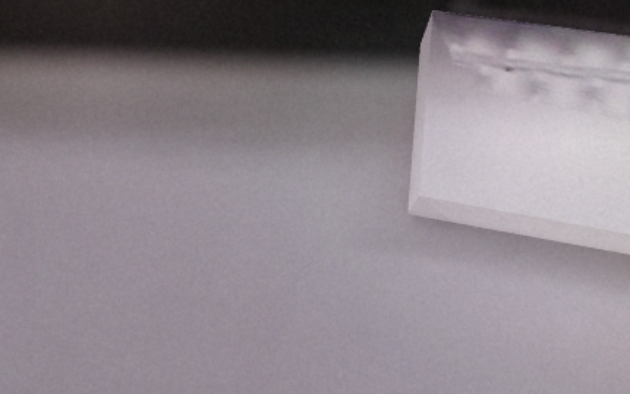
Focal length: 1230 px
the white rectangular box at pixel (558, 100) distance to camera: 37 in
the spot at (421, 188) depth from viewpoint: 37 in
range to the spot at (532, 44): 38 in
the spot at (503, 132) z distance from camera: 37 in
the spot at (463, 46) depth (from camera): 38 in
the spot at (541, 123) depth value: 37 in
straight-line distance the white rectangular box at pixel (558, 100) to the spot at (541, 123): 1 in
